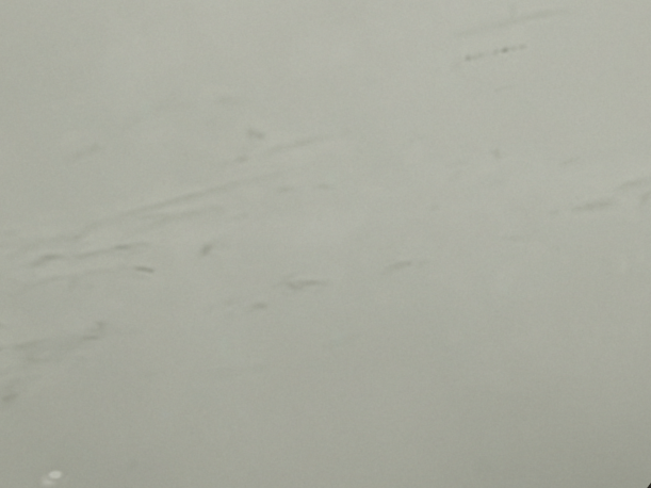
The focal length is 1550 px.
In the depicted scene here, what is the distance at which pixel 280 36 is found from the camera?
0.995 m

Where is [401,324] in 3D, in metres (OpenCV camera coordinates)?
(0.054, 0.057, 1.106)

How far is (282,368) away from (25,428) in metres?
0.183

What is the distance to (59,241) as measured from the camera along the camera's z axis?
99.3 centimetres

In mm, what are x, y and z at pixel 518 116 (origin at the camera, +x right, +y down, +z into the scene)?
(133, -87, 1078)

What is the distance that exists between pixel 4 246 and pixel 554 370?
430mm

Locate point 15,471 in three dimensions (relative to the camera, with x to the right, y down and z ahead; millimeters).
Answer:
(-210, 154, 1042)

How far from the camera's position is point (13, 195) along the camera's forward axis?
972 mm

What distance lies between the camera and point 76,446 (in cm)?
105.1

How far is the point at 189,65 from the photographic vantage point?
0.981 meters

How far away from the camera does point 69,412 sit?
1.040m

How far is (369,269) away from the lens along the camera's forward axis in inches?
42.54

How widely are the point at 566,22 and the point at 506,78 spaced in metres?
0.055

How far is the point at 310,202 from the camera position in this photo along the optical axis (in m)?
1.046

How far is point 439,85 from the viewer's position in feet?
3.437
